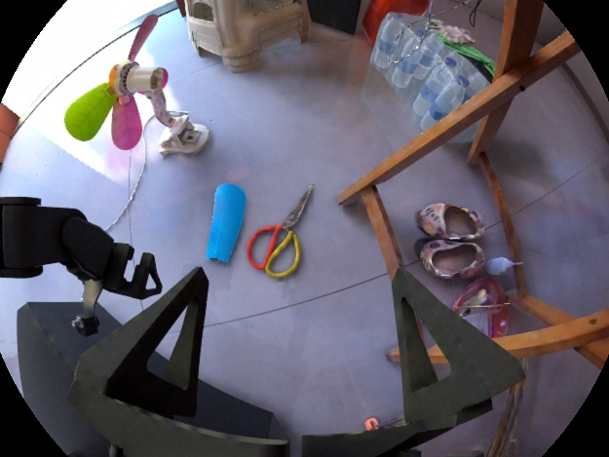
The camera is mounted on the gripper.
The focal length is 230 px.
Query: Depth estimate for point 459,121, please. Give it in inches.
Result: 9.0 inches.
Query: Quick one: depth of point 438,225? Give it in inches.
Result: 16.7 inches.
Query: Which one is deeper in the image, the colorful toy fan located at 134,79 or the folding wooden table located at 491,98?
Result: The colorful toy fan.
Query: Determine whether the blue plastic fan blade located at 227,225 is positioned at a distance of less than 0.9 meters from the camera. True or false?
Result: True.
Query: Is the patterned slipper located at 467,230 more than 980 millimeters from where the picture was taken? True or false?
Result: False.
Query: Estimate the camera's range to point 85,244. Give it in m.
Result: 0.169 meters.
